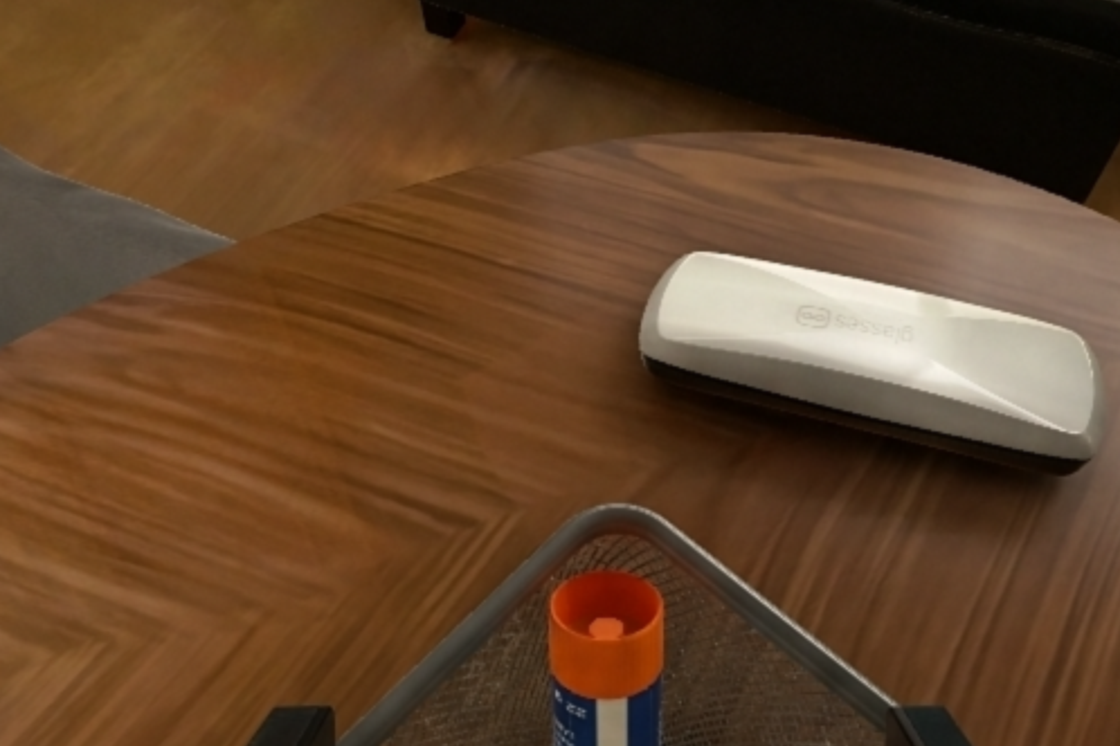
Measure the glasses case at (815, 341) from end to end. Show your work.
Real size ≈ 16.2 cm
Edges: (648, 301), (1106, 412)
Apparent size = √((1106 - 648)² + (412 - 301)²) = 471 px
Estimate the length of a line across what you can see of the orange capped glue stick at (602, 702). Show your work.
Real size ≈ 2.5 cm
Edges: (551, 702), (660, 702)
Apparent size = 660 - 551 = 109 px
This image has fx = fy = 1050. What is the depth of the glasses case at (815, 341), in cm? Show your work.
Depth = focal length · real size / apparent size = 1050 · 16.2 / 471 = 36.1 cm
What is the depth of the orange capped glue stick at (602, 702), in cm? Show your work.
Depth = focal length · real size / apparent size = 1050 · 2.5 / 109 = 24.1 cm
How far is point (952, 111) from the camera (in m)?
1.629
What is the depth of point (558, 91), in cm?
192.4
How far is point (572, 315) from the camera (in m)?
0.427
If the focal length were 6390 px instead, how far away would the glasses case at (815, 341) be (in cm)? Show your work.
Depth = focal length · real size / apparent size = 6390 · 16.2 / 471 = 219.8 cm
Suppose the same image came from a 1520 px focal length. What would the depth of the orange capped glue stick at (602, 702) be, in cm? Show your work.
Depth = focal length · real size / apparent size = 1520 · 2.5 / 109 = 34.9 cm
